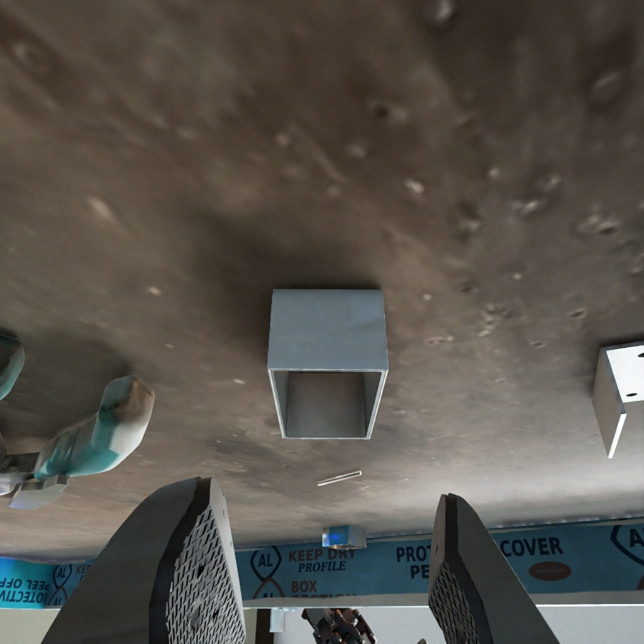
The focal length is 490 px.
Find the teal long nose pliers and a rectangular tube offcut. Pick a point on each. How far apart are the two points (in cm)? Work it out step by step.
Teal long nose pliers: at (111, 431), depth ≈ 13.9 cm
Rectangular tube offcut: at (303, 405), depth ≈ 14.4 cm
Offset in the image plane ≈ 5.5 cm
Depth offset = 14.4 - 13.9 = 0.5 cm
Total distance = √(offset in the image plane² + depth offset²) = √(5.5² + 0.5²) = 5.5 cm
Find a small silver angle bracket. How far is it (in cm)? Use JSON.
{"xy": [626, 360], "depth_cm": 13.6}
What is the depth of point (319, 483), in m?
0.26
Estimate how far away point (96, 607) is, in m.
0.07
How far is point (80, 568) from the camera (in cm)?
59.0
